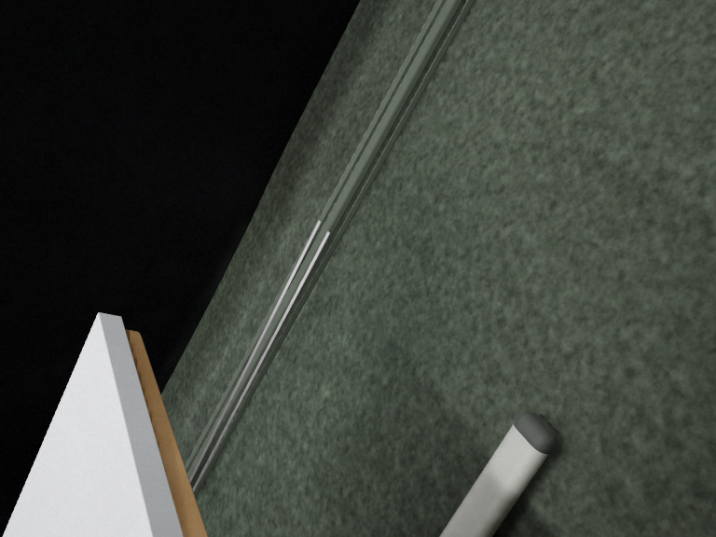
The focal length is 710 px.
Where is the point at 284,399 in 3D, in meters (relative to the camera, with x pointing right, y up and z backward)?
(-0.151, -0.271, -1.466)

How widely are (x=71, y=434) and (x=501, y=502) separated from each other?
56.3 centimetres

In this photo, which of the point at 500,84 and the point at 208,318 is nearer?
the point at 500,84

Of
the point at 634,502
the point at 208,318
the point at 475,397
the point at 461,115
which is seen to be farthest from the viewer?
the point at 208,318

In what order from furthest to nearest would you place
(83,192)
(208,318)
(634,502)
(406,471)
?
(208,318) → (83,192) → (406,471) → (634,502)

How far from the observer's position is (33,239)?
134.7cm

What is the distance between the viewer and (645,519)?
0.81m

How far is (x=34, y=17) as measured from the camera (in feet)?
3.77

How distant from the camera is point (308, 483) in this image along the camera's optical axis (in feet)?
4.38

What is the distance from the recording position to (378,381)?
4.057 feet

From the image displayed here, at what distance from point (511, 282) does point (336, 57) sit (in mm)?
813

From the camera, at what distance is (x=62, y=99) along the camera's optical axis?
1.25m

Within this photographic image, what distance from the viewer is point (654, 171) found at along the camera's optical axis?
0.90m

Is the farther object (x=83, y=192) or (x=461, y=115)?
(x=83, y=192)

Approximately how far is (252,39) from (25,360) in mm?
820

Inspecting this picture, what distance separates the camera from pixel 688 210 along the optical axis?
0.85 m

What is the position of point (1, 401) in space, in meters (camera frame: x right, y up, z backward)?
(-0.778, -0.290, -1.546)

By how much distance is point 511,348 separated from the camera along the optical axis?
1.02 metres

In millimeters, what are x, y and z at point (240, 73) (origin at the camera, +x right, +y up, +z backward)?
(-225, 376, -1363)

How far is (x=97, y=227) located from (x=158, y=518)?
1051 mm

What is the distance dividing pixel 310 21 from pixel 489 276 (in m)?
0.64

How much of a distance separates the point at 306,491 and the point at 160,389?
1.862 ft
